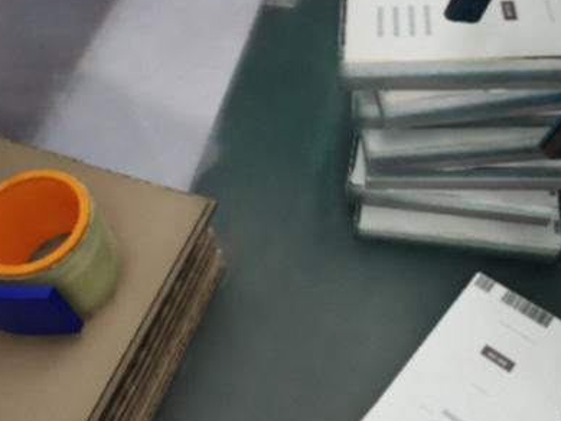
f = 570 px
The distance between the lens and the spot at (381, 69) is 36.5 cm.
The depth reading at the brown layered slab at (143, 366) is 37.4 cm.
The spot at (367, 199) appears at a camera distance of 47.2 cm.
